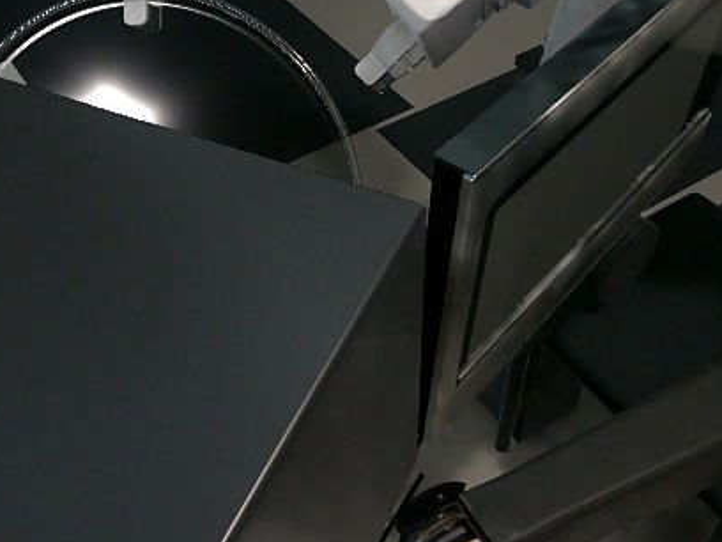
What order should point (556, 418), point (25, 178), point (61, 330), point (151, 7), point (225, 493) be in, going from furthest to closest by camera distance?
point (556, 418)
point (151, 7)
point (25, 178)
point (61, 330)
point (225, 493)

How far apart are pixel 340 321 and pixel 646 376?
841mm

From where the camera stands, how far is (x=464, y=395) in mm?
713

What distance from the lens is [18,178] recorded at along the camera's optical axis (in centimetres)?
49.8

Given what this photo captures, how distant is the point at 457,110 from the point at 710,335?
120.4 cm

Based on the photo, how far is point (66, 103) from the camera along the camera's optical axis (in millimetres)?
546

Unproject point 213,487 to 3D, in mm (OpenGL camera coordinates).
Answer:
(-65, -95, -364)

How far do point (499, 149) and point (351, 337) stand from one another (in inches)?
6.42

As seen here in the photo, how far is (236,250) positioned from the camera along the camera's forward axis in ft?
1.493

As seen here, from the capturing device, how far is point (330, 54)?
2456mm

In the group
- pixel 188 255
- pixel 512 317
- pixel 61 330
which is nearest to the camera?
pixel 61 330

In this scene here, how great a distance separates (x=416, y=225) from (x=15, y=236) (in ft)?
0.762

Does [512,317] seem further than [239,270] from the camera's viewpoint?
Yes

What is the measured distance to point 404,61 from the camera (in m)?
0.655

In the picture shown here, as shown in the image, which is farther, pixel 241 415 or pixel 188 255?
pixel 188 255

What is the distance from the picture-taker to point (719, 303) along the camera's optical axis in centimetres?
123.9

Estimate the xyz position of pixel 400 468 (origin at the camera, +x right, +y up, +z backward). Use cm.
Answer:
(2.9, -15.1, -64.5)

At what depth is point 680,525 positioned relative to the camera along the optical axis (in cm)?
149.5

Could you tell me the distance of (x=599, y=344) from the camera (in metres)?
1.193

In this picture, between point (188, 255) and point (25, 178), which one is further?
point (25, 178)

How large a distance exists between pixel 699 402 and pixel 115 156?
749 millimetres

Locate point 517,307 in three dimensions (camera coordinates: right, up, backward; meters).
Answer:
(0.132, -0.031, -0.722)

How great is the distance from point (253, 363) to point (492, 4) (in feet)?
1.147
